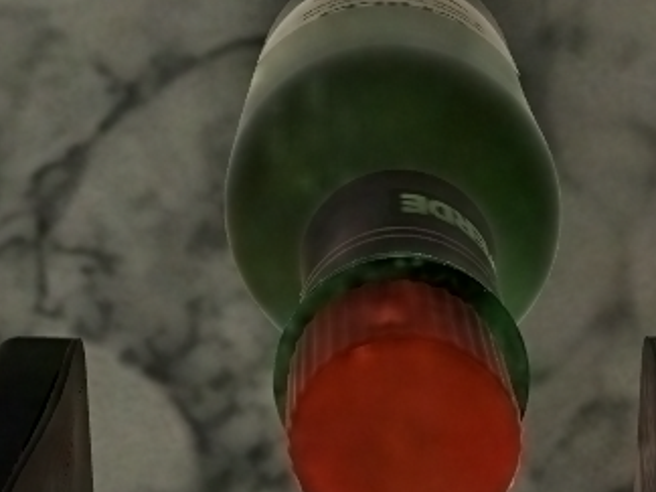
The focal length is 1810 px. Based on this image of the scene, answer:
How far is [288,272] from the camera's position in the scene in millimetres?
240

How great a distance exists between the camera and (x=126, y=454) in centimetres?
36.9

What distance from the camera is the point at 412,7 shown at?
286 millimetres

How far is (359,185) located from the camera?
227 mm

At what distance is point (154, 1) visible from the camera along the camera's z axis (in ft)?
1.12

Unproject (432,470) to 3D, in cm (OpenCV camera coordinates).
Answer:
(1.0, 2.2, 17.6)

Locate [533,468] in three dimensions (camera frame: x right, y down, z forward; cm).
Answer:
(4.2, 4.5, 36.8)

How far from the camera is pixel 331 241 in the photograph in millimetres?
214

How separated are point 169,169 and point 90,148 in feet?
0.05

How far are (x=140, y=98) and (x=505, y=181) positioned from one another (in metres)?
0.13

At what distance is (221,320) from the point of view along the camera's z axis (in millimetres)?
360

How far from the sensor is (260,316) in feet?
1.18

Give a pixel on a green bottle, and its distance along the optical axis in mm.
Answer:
(395,118), 237 mm
